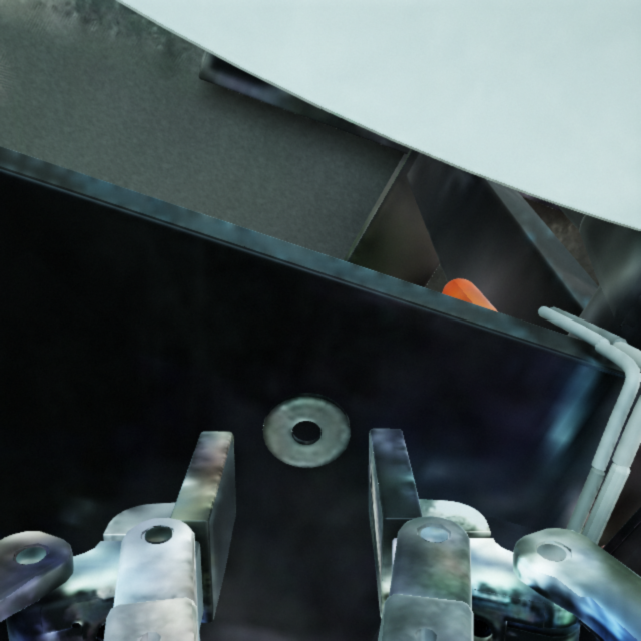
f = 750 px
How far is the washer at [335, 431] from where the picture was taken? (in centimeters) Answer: around 17.8 centimeters
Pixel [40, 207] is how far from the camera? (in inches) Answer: around 6.1 inches
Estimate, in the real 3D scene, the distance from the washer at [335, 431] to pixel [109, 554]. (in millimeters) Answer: around 65 millimeters
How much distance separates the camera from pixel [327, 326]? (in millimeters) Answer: around 167 millimeters
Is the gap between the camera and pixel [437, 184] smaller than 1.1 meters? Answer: yes
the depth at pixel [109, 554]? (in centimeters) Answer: around 12.7 centimeters
